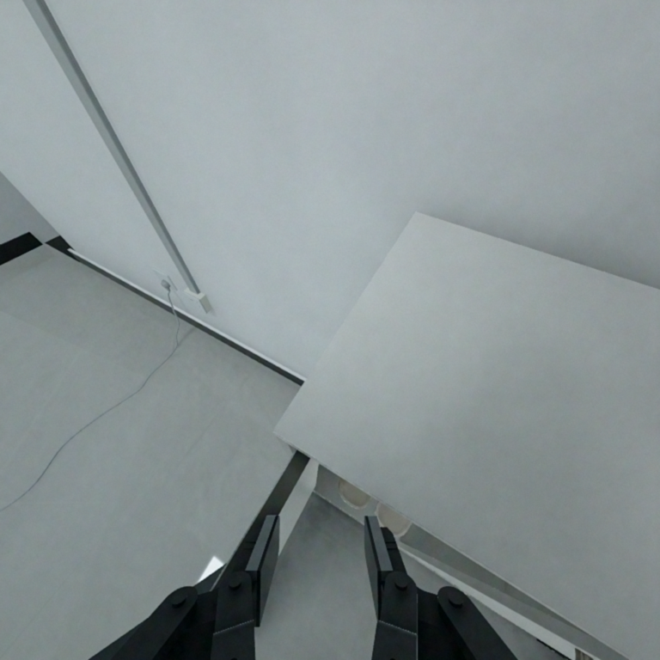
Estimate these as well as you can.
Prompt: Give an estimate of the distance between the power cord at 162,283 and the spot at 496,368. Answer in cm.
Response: About 114.6 centimeters, straight-line.

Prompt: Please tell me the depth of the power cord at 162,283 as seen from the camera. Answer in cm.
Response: Close to 98.8 centimeters.

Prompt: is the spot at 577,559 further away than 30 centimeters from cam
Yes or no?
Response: no

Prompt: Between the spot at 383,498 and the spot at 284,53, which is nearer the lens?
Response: It looks like the spot at 383,498 is nearer.

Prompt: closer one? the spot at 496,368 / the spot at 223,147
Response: That's the spot at 496,368.

